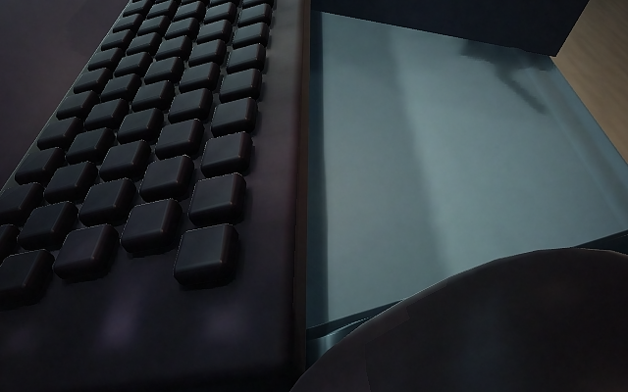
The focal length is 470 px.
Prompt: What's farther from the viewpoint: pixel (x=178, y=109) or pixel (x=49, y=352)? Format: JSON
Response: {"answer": "pixel (x=178, y=109)"}

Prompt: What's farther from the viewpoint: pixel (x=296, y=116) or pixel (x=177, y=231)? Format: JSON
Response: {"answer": "pixel (x=296, y=116)"}

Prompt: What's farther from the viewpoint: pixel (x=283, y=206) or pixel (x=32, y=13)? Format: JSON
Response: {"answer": "pixel (x=32, y=13)"}

